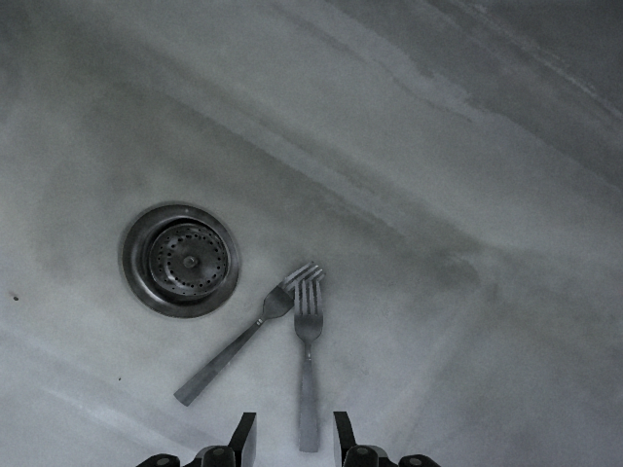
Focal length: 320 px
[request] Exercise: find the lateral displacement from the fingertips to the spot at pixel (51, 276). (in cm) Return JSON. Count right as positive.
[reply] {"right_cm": -24.2}
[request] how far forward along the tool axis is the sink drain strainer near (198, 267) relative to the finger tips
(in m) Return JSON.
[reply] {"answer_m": 0.170}
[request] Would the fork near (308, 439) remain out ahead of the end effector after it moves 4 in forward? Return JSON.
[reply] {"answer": true}
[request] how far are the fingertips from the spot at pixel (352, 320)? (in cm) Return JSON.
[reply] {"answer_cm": 15.8}
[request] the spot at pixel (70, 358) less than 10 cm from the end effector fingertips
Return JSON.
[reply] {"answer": false}
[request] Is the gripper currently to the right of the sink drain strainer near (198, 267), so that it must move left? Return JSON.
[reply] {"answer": true}
